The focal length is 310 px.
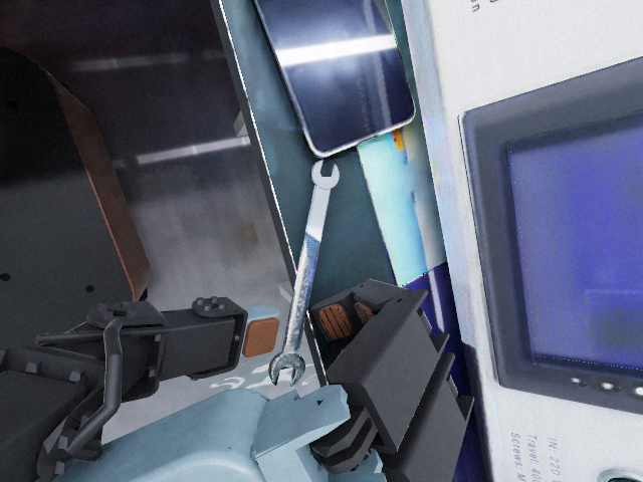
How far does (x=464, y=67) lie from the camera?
0.139 metres

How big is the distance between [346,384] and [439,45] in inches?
5.82

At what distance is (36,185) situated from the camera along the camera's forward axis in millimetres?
481

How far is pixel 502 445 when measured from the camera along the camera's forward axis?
0.611ft

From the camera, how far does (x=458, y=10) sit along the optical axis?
0.441ft

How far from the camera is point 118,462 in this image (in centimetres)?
7.9

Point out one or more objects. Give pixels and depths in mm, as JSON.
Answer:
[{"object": "silver wrench", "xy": [322, 201], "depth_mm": 175}, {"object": "black smartphone", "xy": [341, 104], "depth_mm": 168}]

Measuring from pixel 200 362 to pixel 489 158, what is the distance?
0.158 m

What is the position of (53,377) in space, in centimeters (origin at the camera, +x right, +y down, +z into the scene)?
(-7.9, 4.0, 9.3)

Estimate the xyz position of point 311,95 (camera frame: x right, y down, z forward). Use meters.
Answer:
(-0.005, -0.075, 0.162)

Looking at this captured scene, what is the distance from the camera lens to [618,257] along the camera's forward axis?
0.128 meters

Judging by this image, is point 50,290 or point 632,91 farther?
point 50,290

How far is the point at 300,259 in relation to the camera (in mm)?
174

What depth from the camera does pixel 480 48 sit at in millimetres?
134

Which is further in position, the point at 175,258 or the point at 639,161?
the point at 175,258

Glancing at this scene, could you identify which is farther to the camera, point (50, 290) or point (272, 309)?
point (50, 290)

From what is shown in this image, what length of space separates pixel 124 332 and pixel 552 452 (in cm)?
21.9

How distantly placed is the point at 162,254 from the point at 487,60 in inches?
32.44
